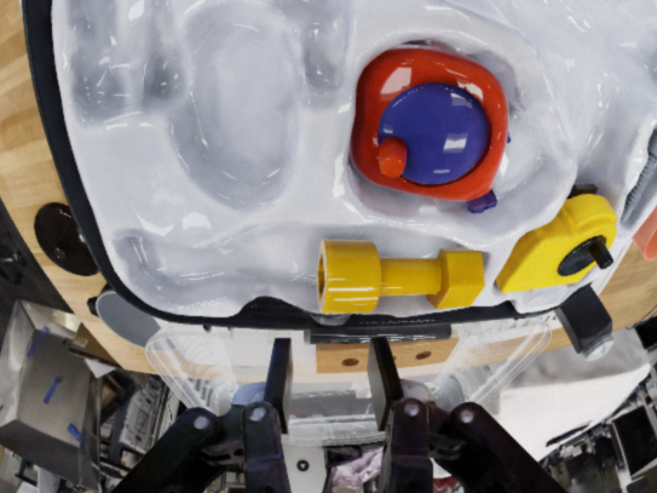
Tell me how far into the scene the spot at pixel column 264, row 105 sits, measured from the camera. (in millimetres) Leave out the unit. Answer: 88
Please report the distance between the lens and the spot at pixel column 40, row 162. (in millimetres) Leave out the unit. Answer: 236
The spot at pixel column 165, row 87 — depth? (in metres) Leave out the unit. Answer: 0.085
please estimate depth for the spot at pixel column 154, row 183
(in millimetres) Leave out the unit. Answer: 97
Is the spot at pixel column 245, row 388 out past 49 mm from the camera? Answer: yep
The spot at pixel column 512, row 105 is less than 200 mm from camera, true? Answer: yep
